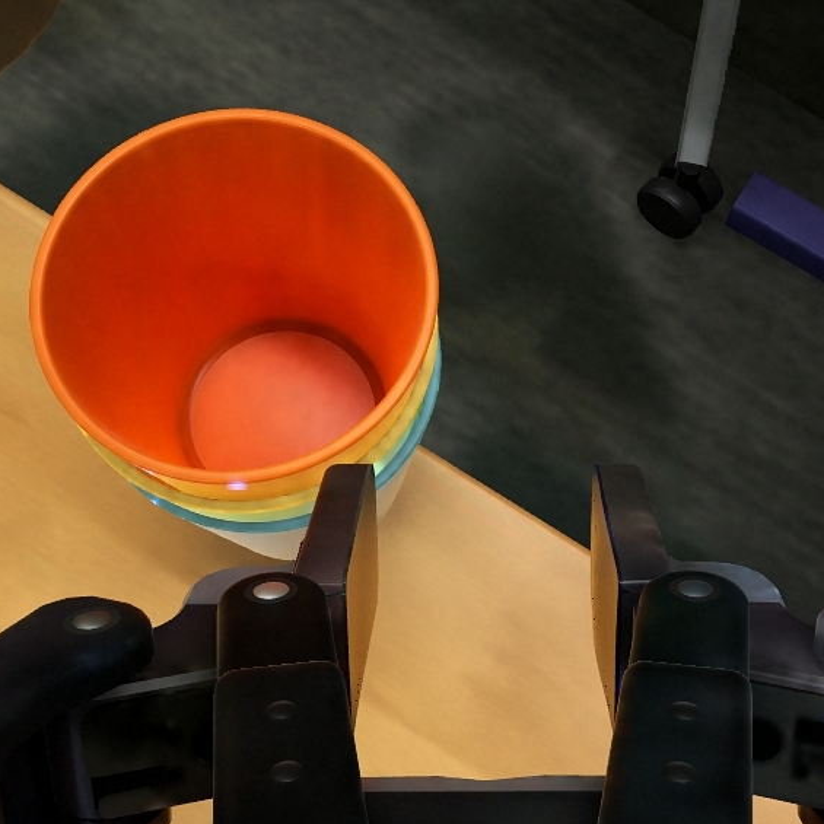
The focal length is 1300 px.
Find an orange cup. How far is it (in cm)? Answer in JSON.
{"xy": [250, 356], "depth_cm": 32.9}
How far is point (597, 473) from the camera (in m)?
0.178
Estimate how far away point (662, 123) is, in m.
1.246
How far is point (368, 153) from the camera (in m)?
0.256
